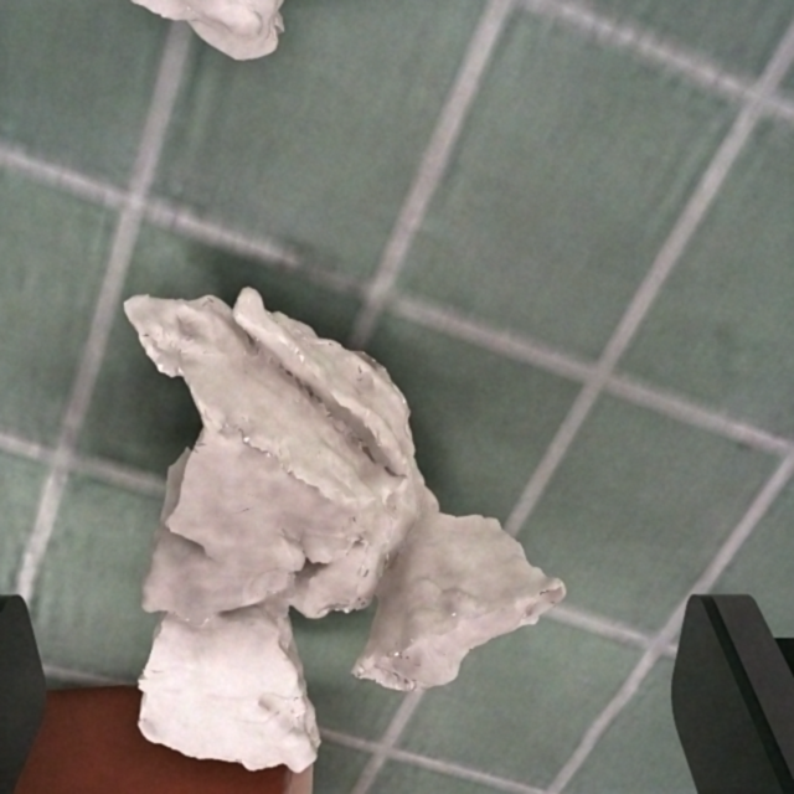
What's the planar correction from the current tool axis to the crumpled tissue at (269, 393)?
Left 1.2 cm, up 2.7 cm

What's the planar correction from the current tool axis to the surface at (329, 407)?
Left 0.4 cm, up 2.2 cm

What's the planar correction from the current tool axis to the surface at (65, 159)?
Left 4.2 cm, up 5.3 cm

What's the planar correction from the current tool axis to the surface at (21, 391)?
Left 5.6 cm, up 1.5 cm

would 3 cm of forward travel leave the gripper short of the crumpled tissue at (269, 393)
No

How much does the wrist need to advance for the fingertips to be even with the surface at (329, 407)?
1.8 cm

Going 7.2 cm along the direction the fingers point: short of the surface at (21, 391) still?
No

If the gripper moves 7 cm in the direction it points, is it still short of the surface at (65, 159), or not?
No

